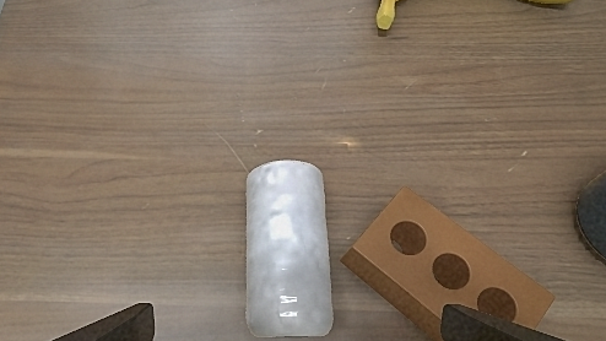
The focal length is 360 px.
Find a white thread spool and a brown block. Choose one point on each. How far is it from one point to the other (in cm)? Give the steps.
White thread spool: at (272, 227), depth: about 19.8 cm
Brown block: at (407, 211), depth: about 20.9 cm
Gap in the image plane: about 8.0 cm
Depth gap = 20.9 - 19.8 = 1.1 cm
Total distance = sqrt(gap in the image plane^2 + depth gap^2) = sqrt(8.0^2 + 1.1^2) = 8.1 cm
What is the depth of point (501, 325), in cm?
8.6
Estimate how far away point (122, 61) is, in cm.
29.8
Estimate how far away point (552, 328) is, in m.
0.22
